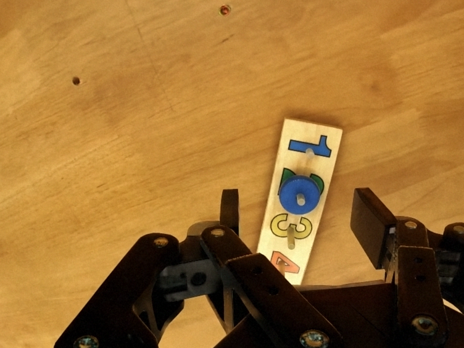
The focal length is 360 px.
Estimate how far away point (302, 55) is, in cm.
30.8
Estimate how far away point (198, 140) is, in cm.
33.8
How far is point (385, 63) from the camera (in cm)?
30.6
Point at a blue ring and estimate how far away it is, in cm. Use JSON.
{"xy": [310, 187], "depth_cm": 32.4}
